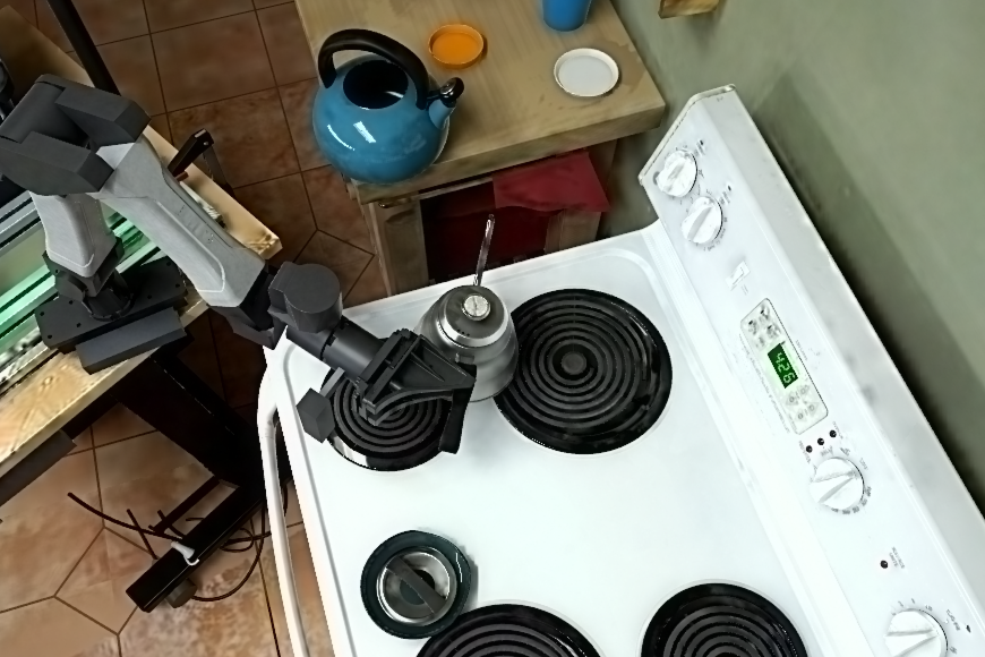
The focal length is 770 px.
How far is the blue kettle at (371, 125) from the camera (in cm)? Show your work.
True size ≈ 19.5 cm
Endpoints: (353, 178), (400, 44)
Apparent size = sqrt((400 - 353)^2 + (178 - 44)^2) = 142 px
Depth = focal length * true size / apparent size = 770 * 19.5 / 142 = 105.7 cm
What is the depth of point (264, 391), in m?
1.09
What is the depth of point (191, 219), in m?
0.76
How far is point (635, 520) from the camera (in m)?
0.95
